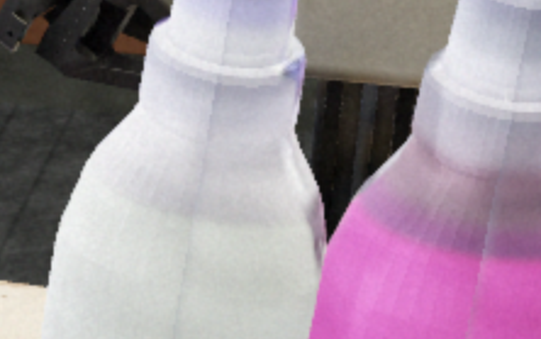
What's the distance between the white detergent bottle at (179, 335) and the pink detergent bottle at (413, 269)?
roughly 8.1 cm
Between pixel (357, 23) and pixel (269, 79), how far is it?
Roughly 69.2 cm.
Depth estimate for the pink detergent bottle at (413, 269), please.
Looks like 40.6 cm.
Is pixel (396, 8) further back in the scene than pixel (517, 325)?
Yep
